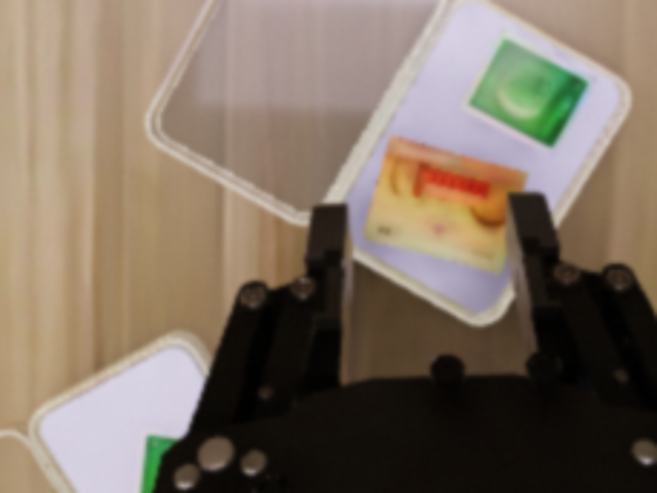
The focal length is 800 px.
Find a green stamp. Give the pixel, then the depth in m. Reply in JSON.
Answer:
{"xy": [540, 96], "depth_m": 0.211}

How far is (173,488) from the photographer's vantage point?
0.129 meters

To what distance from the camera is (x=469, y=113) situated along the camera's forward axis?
21.6 cm

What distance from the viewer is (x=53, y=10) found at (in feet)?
0.740

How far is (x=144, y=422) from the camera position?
24.9cm

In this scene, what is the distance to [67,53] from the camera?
0.229m

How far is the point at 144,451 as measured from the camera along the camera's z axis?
0.250 m

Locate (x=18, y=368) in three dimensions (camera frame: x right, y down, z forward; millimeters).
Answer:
(-94, 35, 256)

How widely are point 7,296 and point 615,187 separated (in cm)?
18.3

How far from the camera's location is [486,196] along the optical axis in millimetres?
219

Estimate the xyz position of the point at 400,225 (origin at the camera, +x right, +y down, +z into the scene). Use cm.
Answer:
(2.0, -0.7, 22.3)

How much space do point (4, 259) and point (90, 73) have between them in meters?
0.063

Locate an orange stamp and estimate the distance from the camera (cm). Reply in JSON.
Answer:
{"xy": [420, 219], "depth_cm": 22.2}

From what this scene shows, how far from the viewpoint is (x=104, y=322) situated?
25.0cm

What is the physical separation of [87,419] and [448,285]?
11.4 centimetres

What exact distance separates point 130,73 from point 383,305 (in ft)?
0.329
